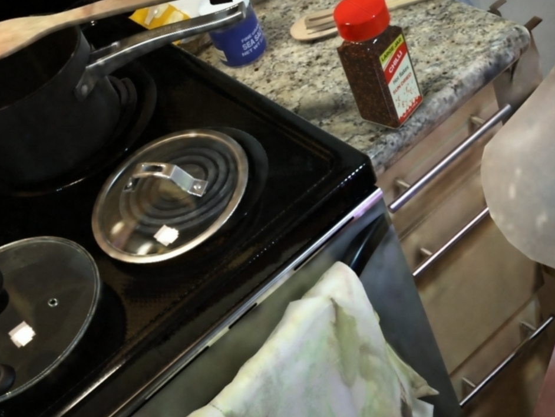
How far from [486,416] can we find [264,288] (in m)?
0.696

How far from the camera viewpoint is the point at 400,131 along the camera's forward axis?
3.621ft

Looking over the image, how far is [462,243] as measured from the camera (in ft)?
4.251

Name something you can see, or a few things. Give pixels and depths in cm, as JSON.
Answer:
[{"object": "clear glass lid", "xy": [138, 208], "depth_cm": 102.4}, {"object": "wooden spatula", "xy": [311, 25], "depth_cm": 128.4}, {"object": "wooden spoon", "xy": [32, 28], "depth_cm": 99.1}]

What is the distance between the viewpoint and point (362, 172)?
99.4 cm

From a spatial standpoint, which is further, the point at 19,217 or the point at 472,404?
the point at 472,404

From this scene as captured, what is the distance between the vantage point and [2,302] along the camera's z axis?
94.5 cm

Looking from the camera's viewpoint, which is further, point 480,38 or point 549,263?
point 480,38

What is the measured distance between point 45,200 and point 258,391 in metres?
0.358

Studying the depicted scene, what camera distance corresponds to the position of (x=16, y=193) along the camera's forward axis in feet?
3.791

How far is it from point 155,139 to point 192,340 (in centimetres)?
25.5

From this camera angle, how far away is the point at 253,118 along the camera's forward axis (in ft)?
3.638

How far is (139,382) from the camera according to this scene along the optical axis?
0.930 meters

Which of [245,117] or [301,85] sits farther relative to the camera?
[301,85]

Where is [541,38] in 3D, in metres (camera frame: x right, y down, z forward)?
(0.580, -0.372, 2.199)

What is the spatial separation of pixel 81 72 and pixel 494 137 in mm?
624

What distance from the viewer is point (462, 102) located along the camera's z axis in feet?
3.721

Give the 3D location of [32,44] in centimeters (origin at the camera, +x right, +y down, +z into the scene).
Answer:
(-29.4, -19.7, 120.3)
